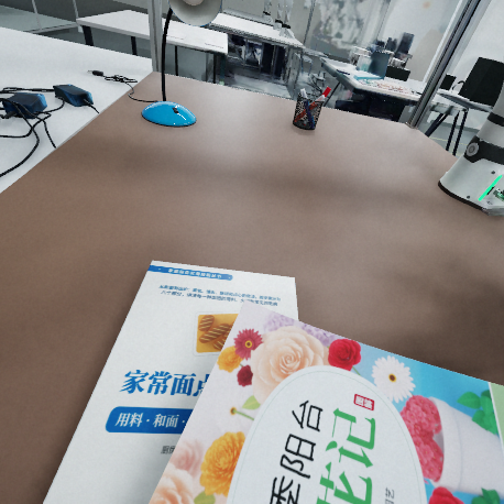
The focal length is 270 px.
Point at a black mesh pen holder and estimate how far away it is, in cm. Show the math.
Pixel: (308, 126)
Edges: (301, 128), (312, 93)
Size in the image = √((312 - 301)² + (128 - 93)²) = 37 px
Physical size ≈ 13.1 cm
Distance from the camera = focal length · physical size / size in the image = 270 · 13.1 / 37 = 95.6 cm
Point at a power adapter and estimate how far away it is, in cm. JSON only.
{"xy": [23, 99], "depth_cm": 61.2}
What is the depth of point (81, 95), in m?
0.707
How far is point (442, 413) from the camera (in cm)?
17.3
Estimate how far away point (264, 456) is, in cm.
15.5
